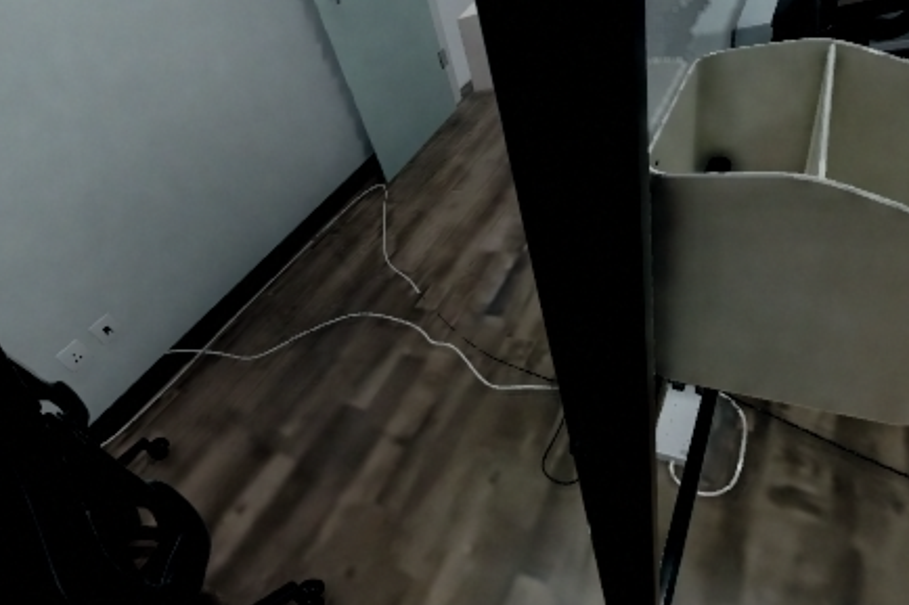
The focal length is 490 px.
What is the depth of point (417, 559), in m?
1.094
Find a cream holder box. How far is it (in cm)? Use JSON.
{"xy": [901, 178], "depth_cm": 22.5}
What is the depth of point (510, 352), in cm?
145.8
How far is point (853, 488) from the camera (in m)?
0.920
